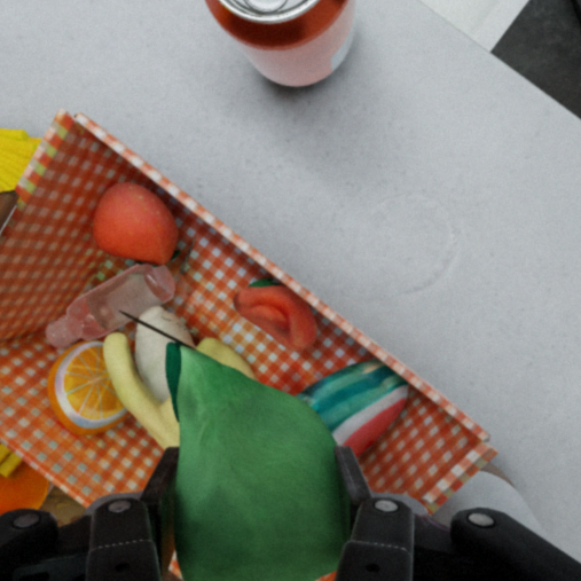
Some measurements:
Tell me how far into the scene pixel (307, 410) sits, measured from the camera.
16.3 cm

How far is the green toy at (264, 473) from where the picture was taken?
13.1 cm

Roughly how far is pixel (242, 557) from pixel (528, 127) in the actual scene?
28.6 cm

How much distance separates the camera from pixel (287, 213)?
32.7 cm

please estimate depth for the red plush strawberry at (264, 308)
27.8 cm

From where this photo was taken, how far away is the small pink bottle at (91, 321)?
32.0 cm

